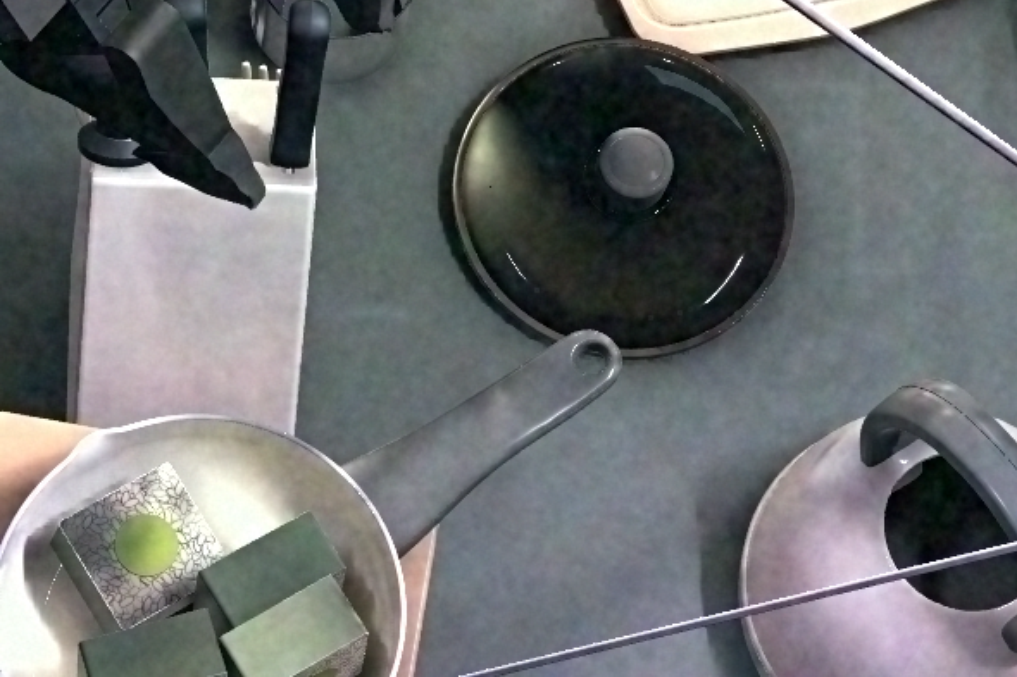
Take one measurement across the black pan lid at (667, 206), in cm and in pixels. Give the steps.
Real size ≈ 12.1 cm
Opposite edges: (457, 155), (790, 237)
Size in the image = √((790 - 457)² + (237 - 155)²) = 343 px
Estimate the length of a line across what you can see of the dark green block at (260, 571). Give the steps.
Real size ≈ 2.0 cm
Opposite edges: (245, 544), (277, 603)
Size in the image = √((277 - 245)² + (603 - 544)²) = 67 px
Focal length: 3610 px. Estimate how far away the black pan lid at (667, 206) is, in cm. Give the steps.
Distance = focal length × real size / size in the image = 3610 × 12.1 / 343 = 127.3 cm
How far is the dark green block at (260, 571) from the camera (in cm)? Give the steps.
Distance = focal length × real size / size in the image = 3610 × 2.0 / 67 = 107.8 cm
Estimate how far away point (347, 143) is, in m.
1.268
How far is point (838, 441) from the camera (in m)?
1.201
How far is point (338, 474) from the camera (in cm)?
105.8
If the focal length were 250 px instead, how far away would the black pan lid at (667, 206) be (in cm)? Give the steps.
Distance = focal length × real size / size in the image = 250 × 12.1 / 343 = 8.8 cm
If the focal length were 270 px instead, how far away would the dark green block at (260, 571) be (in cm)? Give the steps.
Distance = focal length × real size / size in the image = 270 × 2.0 / 67 = 8.1 cm
